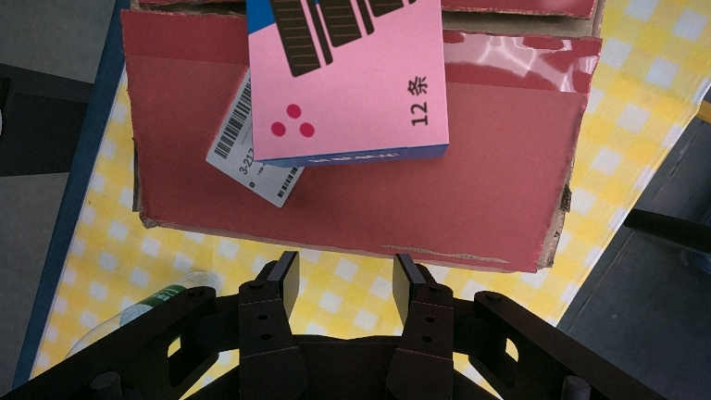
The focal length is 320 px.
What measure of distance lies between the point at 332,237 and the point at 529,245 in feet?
0.47

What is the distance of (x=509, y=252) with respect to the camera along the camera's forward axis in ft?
0.75

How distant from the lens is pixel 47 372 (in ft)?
0.22

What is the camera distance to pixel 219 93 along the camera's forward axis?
222 mm

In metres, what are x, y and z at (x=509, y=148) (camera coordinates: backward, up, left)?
(-0.205, 0.033, -0.099)

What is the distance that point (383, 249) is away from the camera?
245 millimetres

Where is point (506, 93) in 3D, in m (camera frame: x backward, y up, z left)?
(-0.194, 0.065, -0.093)

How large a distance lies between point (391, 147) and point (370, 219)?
3.80 inches

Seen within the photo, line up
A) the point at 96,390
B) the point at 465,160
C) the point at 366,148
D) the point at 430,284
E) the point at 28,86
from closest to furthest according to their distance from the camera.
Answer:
the point at 96,390 < the point at 430,284 < the point at 366,148 < the point at 465,160 < the point at 28,86

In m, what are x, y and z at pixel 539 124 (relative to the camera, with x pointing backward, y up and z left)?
(-0.197, 0.047, -0.114)

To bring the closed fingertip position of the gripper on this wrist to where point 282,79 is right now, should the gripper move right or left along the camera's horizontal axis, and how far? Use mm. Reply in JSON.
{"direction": "left", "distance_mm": 31}

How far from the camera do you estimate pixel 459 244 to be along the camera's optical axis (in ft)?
0.77

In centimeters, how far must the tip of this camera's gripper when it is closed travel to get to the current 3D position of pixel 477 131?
12.6

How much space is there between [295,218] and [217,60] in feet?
0.40

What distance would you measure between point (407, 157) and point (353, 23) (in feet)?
0.24

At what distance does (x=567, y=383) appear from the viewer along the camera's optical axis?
7.0 centimetres

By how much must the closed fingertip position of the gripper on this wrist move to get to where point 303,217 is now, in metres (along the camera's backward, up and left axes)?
(-0.089, 0.023, 0.036)

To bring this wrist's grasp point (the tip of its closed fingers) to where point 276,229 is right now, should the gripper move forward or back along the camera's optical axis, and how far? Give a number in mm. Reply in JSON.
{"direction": "forward", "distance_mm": 97}

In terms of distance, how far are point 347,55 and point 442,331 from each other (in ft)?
0.42

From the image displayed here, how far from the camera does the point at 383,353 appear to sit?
0.261ft

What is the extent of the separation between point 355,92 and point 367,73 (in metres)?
0.01

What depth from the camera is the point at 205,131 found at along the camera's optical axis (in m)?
0.23

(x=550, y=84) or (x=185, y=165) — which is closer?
(x=550, y=84)

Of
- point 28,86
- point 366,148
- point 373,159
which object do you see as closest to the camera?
point 366,148

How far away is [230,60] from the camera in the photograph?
0.701 ft

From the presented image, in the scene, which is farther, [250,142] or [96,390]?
[250,142]

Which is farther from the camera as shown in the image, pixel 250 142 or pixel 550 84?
pixel 250 142
